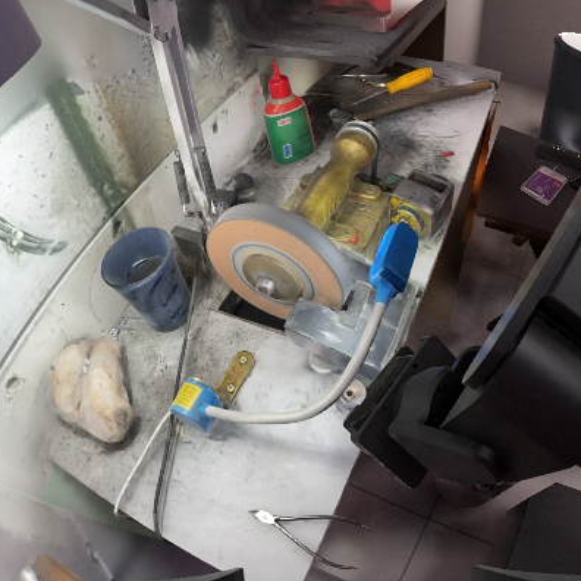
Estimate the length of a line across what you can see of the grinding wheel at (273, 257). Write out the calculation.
Physical size: about 13.9 cm
Edges: (217, 220), (343, 304)
Size in pixels = sqrt((343 - 217)^2 + (304 - 220)^2) = 151 px
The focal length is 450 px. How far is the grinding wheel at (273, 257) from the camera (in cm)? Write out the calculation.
Depth = focal length * physical size / size in pixels = 450 * 13.9 / 151 = 41.4 cm
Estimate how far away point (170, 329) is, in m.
0.48
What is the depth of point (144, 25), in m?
0.26
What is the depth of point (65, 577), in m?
0.37
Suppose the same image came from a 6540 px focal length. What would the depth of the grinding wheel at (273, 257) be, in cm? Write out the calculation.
Depth = focal length * physical size / size in pixels = 6540 * 13.9 / 151 = 602.0 cm
